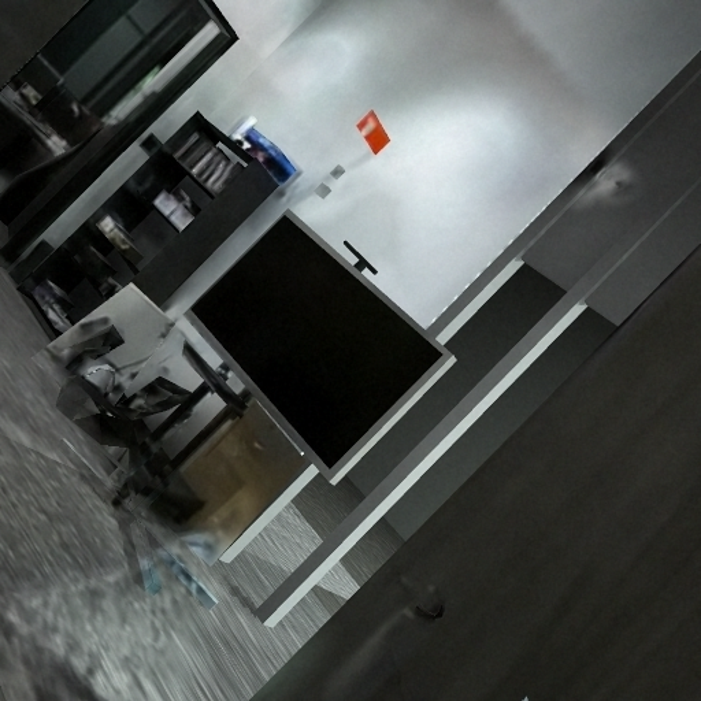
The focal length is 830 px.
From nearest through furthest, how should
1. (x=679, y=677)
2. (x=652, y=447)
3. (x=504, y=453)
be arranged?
(x=679, y=677), (x=652, y=447), (x=504, y=453)

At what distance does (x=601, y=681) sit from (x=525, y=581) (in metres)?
0.173

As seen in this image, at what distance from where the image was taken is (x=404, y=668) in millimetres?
1268

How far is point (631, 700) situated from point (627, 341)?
545mm

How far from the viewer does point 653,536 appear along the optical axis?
3.938 feet

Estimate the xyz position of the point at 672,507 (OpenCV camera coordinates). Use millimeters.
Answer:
(469, 228, 1207)

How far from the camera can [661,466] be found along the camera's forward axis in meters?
1.240

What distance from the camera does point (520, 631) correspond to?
122.0 centimetres

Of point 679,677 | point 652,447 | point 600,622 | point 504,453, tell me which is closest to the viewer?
point 679,677

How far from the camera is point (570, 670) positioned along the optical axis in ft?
3.831

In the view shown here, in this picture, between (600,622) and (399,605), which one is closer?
(600,622)

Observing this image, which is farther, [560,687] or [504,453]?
[504,453]

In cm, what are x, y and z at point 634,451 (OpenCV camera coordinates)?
(43.4, 15.4, 126.8)

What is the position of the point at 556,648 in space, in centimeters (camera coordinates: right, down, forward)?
(29.5, 42.7, 118.8)

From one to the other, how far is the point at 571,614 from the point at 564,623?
17 millimetres

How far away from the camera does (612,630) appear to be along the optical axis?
45.95 inches

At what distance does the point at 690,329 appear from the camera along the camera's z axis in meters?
1.316

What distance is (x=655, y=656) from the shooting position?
1.130 m

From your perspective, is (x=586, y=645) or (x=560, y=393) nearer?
(x=586, y=645)

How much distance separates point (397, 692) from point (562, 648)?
0.259m

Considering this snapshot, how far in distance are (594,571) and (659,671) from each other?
0.156 m

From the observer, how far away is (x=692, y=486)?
120.8 centimetres

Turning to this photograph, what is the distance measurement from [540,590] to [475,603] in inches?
3.96
